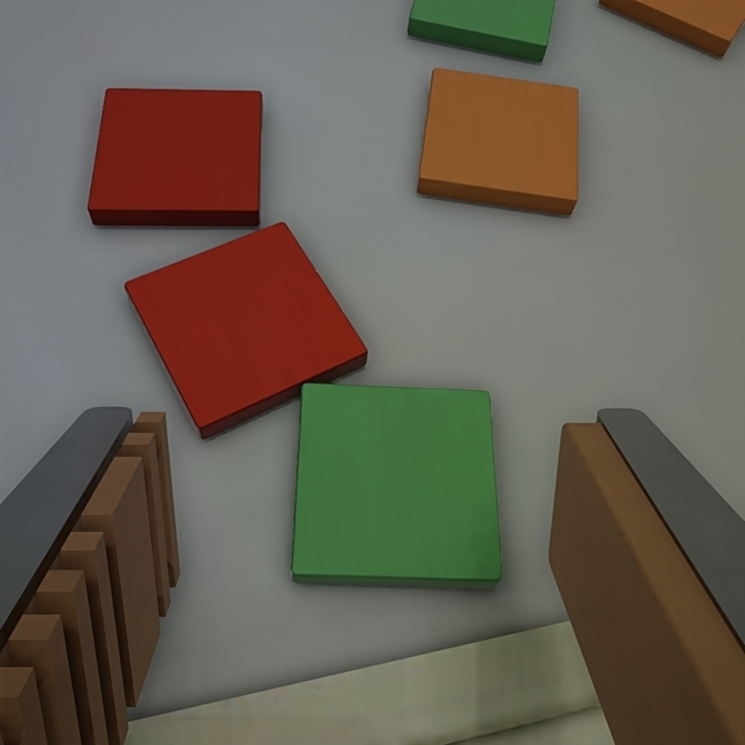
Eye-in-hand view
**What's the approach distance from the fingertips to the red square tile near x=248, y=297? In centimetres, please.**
about 4.6 cm

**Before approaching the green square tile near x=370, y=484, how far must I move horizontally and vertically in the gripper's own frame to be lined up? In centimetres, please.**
right by 0.1 cm, then down by 1.4 cm

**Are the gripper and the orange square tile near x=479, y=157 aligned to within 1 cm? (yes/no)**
no

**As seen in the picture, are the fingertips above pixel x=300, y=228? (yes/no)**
no

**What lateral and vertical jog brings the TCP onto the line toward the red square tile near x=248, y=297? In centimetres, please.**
left by 1.6 cm, then up by 0.4 cm

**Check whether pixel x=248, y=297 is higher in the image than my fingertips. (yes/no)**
yes

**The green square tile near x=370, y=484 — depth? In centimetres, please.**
about 10.1 cm

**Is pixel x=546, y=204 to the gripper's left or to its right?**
right

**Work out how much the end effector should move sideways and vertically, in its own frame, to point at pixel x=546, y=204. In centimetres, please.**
right by 2.8 cm, then up by 1.3 cm

